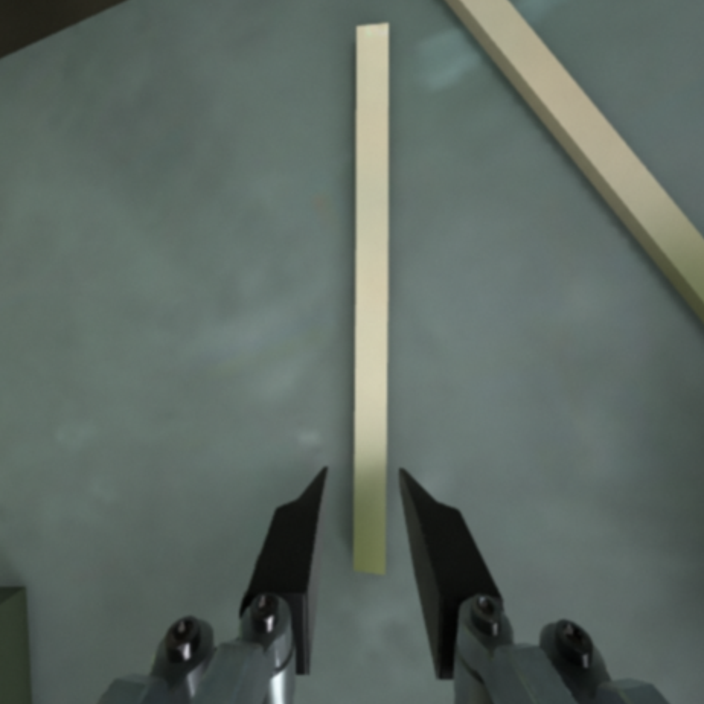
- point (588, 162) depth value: 4.9 in
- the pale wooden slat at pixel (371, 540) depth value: 5.6 in
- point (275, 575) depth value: 2.7 in
